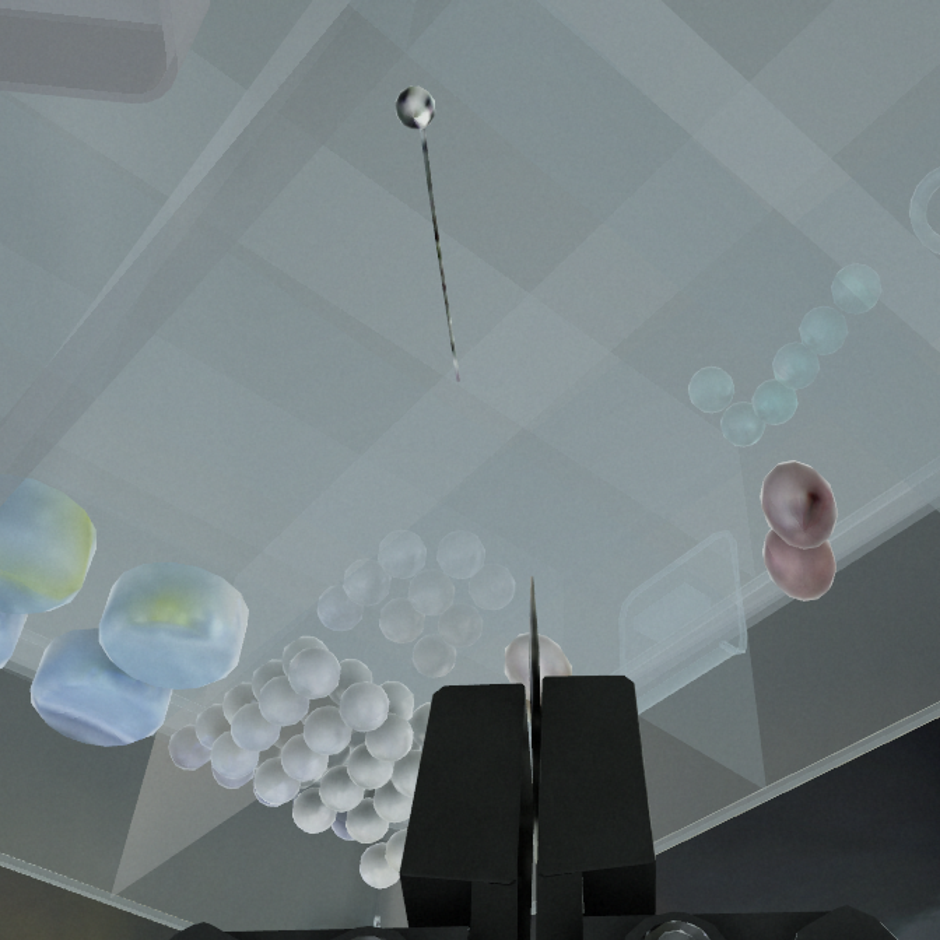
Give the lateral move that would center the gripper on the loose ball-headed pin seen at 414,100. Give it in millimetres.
The side offset from the fingertips to the loose ball-headed pin seen at 414,100 works out to 14 millimetres left.
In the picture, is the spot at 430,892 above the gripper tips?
No.
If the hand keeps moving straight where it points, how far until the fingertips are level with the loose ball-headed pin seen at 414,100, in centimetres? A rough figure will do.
Along the gripper's pointing direction, the loose ball-headed pin seen at 414,100 lies ahead of the fingertips by 6 centimetres.
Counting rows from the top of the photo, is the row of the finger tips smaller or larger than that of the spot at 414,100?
The row number is larger for the finger tips.
